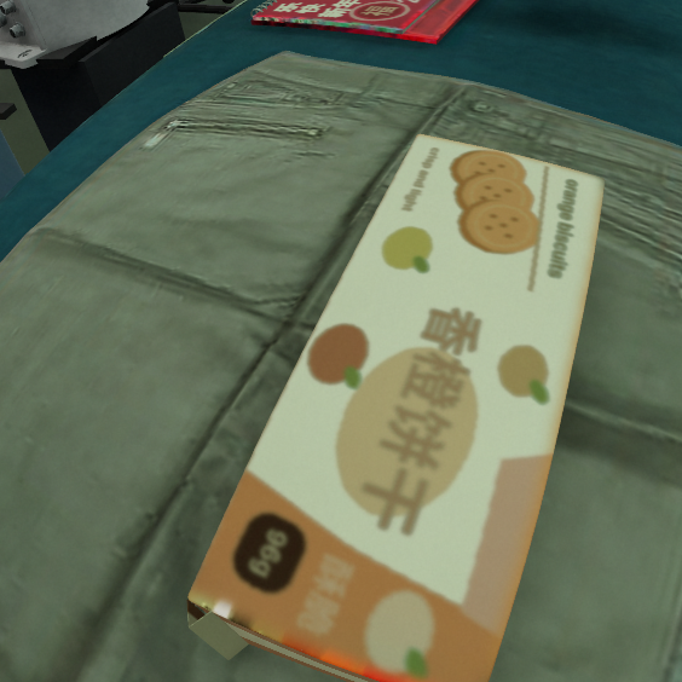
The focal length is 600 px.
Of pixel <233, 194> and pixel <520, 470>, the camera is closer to pixel <520, 470>.
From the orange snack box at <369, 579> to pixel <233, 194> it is 24.8 centimeters.
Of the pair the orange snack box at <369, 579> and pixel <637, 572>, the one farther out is pixel <637, 572>.
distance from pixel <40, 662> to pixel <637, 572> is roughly 23.1 centimeters
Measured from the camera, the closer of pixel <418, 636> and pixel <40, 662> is pixel <418, 636>.
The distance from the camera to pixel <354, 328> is 20.6 centimeters.
